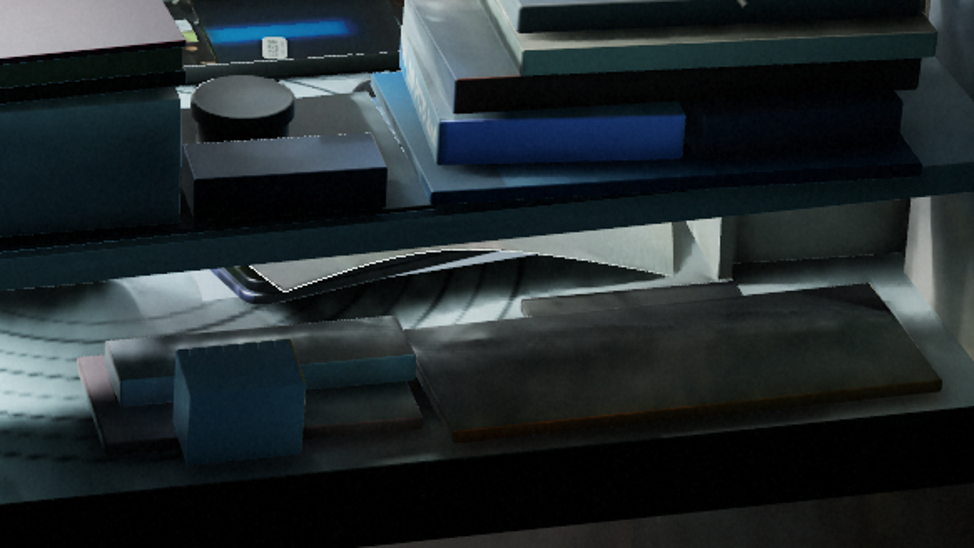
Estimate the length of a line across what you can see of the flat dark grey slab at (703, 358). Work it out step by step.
True size ≈ 17.5 cm
Edge pixels: (422, 387), (912, 337)
Size in pixels = √((912 - 422)² + (387 - 337)²) = 493 px
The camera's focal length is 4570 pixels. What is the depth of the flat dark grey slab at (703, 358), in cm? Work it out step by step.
Depth = focal length × true size / size in pixels = 4570 × 17.5 / 493 = 162.2 cm
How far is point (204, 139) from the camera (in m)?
1.496
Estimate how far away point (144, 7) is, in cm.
146.0
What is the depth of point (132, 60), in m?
1.439
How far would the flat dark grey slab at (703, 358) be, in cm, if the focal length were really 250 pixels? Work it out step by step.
Depth = focal length × true size / size in pixels = 250 × 17.5 / 493 = 8.9 cm
